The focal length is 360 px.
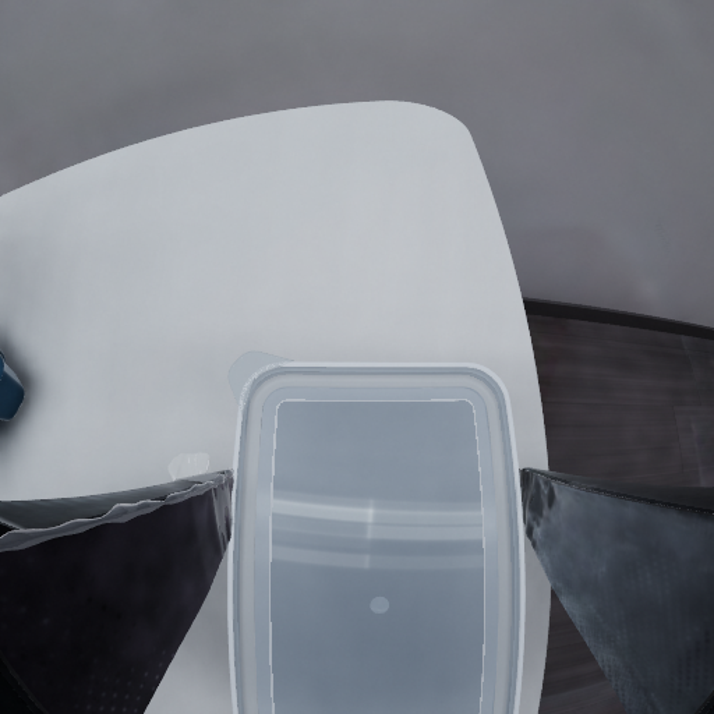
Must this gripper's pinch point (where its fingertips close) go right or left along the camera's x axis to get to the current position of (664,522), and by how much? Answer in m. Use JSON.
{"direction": "right", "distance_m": 0.037}

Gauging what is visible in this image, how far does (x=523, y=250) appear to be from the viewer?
2.208ft

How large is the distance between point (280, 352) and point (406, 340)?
4.3 centimetres

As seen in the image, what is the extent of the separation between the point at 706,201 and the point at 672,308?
411 millimetres

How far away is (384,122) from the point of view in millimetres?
192

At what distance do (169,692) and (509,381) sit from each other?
0.157m

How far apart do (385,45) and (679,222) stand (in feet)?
2.179

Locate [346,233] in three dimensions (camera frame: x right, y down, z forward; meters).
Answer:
(-0.004, -0.052, 0.145)

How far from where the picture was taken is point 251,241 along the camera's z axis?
145 millimetres

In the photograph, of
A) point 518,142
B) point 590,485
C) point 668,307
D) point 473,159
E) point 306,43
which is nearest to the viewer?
point 590,485

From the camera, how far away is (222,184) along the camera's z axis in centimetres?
16.8

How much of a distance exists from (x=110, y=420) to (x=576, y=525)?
0.145m

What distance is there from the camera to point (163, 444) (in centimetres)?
10.7

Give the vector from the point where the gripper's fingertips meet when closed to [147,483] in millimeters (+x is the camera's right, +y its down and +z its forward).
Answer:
(-75, 9, 21)

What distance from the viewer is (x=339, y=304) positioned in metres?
0.128

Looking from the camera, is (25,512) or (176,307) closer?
(25,512)

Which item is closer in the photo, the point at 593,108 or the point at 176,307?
the point at 176,307

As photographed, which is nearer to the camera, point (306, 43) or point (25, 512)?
point (25, 512)

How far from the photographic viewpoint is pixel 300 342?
12.2 cm

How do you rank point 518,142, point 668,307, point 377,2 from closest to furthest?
point 377,2, point 518,142, point 668,307

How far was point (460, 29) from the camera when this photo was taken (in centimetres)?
31.2

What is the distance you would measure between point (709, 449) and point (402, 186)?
45.83 inches

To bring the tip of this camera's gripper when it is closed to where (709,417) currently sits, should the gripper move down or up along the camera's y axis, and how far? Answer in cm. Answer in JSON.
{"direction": "down", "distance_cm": 14.9}

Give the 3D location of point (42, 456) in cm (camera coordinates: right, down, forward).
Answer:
(-13.0, 4.1, 10.3)

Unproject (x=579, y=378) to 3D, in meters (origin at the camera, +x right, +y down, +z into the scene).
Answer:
(0.555, 0.054, 0.773)

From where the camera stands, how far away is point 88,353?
0.124m

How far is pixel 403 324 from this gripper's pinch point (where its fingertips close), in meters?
0.064
